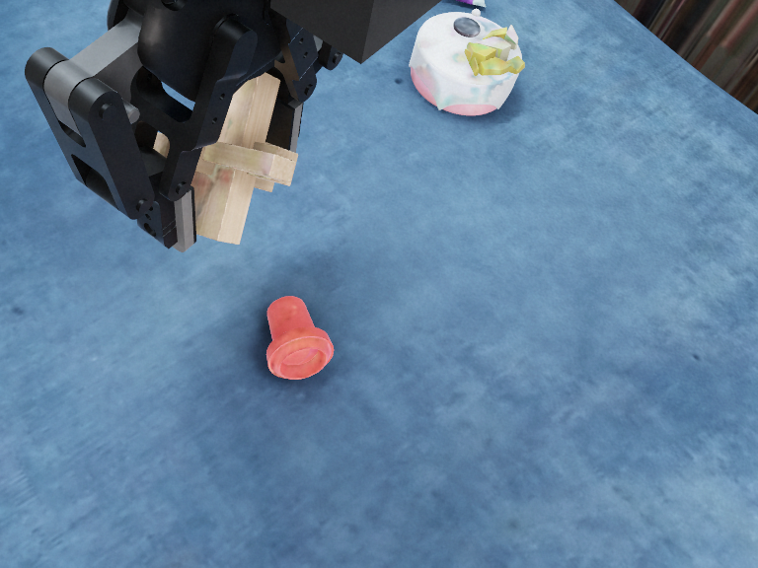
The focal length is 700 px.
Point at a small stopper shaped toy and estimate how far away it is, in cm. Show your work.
Location: (286, 319)
Endpoints: (300, 299), (300, 378)
Size in pixels = 378 - 299 = 79 px
Actual size ≈ 3.8 cm
Distance from the camera = focal length * actual size / size in pixels = 700 * 3.8 / 79 = 33.7 cm
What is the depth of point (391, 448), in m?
0.328
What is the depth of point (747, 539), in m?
0.336
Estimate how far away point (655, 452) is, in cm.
35.3
